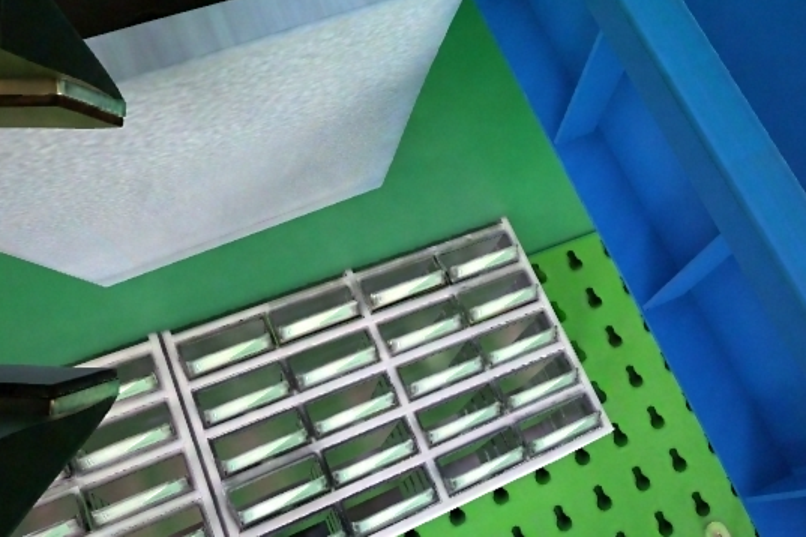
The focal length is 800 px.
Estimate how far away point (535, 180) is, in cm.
72.5
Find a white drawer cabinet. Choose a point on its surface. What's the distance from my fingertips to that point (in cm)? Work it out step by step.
Where the fingertips would meet: at (58, 246), depth ≈ 16.0 cm
White drawer cabinet: at (317, 396), depth ≈ 66.9 cm
Forward = object depth - fingertip depth = 66.9 - 16.0 = 50.9 cm
Right of the fingertips ≈ -3.9 cm
Down from the fingertips ≈ 13.1 cm
Total distance = √(forward² + right² + down²) = √(50.9² + (-3.9)² + 13.1²) = 52.7 cm
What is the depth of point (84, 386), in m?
0.15
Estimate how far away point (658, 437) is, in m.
0.88
